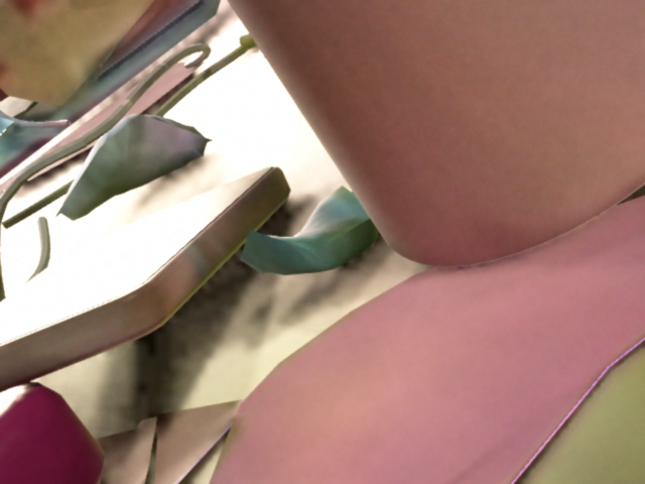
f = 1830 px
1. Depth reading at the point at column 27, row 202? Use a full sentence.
The point at column 27, row 202 is at a depth of 78.3 centimetres.
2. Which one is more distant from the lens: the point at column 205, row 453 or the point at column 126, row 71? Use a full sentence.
Of the point at column 205, row 453 and the point at column 126, row 71, the one farther from the camera is the point at column 126, row 71.
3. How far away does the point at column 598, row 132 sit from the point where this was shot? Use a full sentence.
Measured from the camera, the point at column 598, row 132 is 39.0 centimetres away.
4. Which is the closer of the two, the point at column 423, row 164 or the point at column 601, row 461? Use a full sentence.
Measured from the camera, the closer of the point at column 423, row 164 and the point at column 601, row 461 is the point at column 601, row 461.
